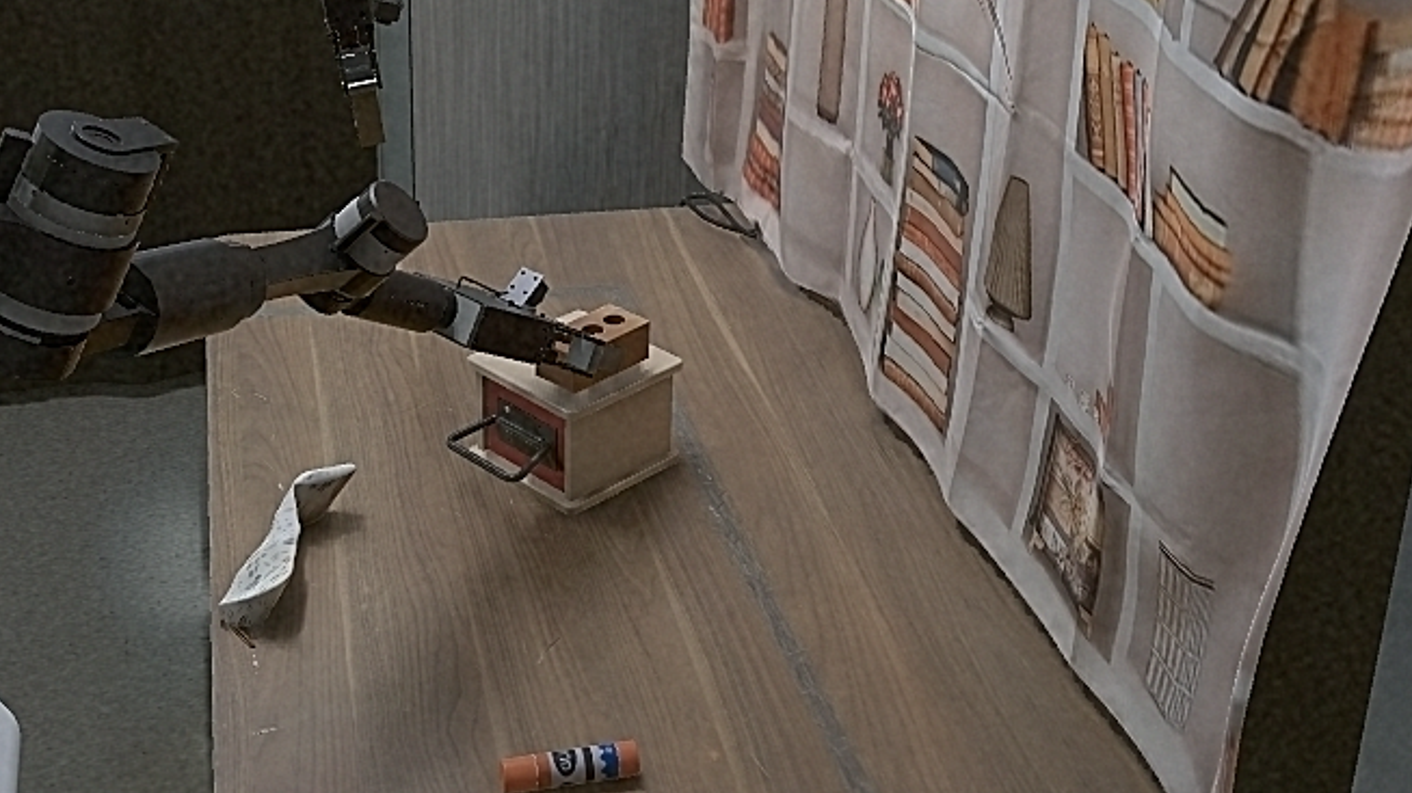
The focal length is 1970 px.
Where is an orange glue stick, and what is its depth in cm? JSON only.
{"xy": [578, 765], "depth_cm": 149.2}
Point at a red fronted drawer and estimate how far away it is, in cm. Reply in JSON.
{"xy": [509, 422], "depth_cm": 188.0}
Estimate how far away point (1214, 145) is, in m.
1.306
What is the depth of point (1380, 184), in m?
1.162
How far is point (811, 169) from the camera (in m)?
2.231
